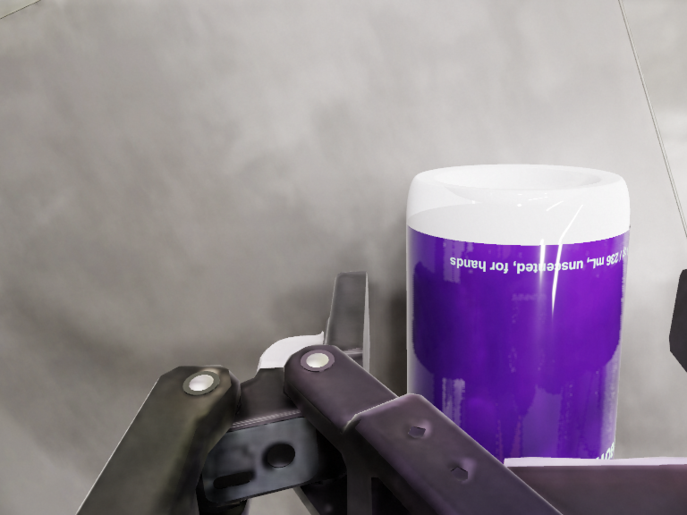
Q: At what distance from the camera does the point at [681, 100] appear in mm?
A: 989 millimetres, roughly.
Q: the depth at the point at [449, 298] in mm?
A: Its depth is about 137 millimetres.
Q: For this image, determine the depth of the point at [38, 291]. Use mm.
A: 185 millimetres or so.
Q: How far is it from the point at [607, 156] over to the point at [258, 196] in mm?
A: Around 87 millimetres.
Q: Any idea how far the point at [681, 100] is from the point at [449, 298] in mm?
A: Straight line: 1000 millimetres.
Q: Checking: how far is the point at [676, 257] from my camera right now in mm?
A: Roughly 175 millimetres.
